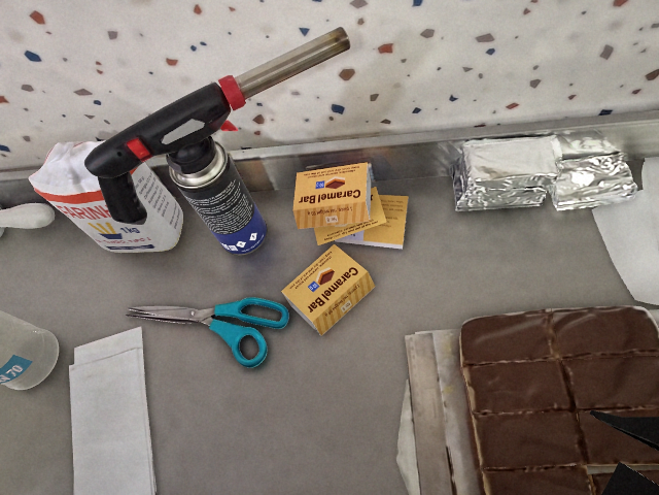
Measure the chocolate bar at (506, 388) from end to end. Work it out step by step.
Real size ≈ 10.3 cm
Edges: (466, 390), (568, 386)
Apparent size = sqrt((568 - 466)^2 + (390 - 386)^2) = 102 px
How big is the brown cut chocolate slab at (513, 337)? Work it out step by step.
Real size ≈ 10.4 cm
Edges: (459, 341), (555, 334)
Apparent size = sqrt((555 - 459)^2 + (341 - 334)^2) = 96 px
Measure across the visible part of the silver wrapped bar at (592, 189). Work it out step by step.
Real size ≈ 6.2 cm
Edges: (588, 159), (595, 206)
Apparent size = sqrt((595 - 588)^2 + (206 - 159)^2) = 48 px
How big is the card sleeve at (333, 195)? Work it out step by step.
Real size ≈ 9.7 cm
Edges: (293, 200), (370, 191)
Apparent size = sqrt((370 - 293)^2 + (200 - 191)^2) = 78 px
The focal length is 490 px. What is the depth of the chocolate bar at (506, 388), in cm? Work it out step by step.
Distance = focal length * real size / apparent size = 490 * 10.3 / 102 = 49.5 cm
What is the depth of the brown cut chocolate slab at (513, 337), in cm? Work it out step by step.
Distance = focal length * real size / apparent size = 490 * 10.4 / 96 = 53.1 cm
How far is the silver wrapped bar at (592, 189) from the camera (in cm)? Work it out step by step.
Distance = focal length * real size / apparent size = 490 * 6.2 / 48 = 63.3 cm
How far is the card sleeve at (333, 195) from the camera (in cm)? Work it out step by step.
Distance = focal length * real size / apparent size = 490 * 9.7 / 78 = 60.9 cm
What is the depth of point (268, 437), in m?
0.56
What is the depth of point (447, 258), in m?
0.62
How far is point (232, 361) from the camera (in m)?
0.60
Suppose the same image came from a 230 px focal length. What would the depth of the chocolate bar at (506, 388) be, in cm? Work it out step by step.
Distance = focal length * real size / apparent size = 230 * 10.3 / 102 = 23.2 cm
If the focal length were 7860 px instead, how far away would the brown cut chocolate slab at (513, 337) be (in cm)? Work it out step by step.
Distance = focal length * real size / apparent size = 7860 * 10.4 / 96 = 851.5 cm
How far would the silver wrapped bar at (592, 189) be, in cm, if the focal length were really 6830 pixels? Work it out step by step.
Distance = focal length * real size / apparent size = 6830 * 6.2 / 48 = 882.2 cm
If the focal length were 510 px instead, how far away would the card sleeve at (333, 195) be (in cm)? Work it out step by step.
Distance = focal length * real size / apparent size = 510 * 9.7 / 78 = 63.4 cm
